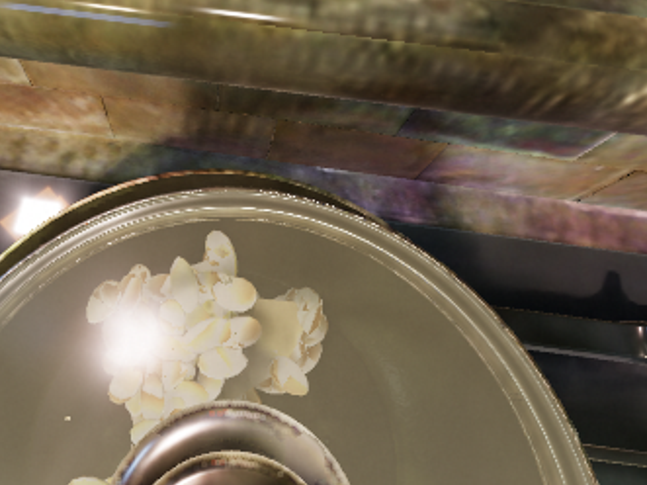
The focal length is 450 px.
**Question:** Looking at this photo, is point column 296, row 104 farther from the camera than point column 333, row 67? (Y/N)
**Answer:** Y.

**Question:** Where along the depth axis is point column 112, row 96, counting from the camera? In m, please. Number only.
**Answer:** 0.22

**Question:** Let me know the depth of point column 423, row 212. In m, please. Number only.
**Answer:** 0.30

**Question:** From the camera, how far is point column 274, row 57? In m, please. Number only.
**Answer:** 0.12

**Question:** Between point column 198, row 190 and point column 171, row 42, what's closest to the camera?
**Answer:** point column 171, row 42

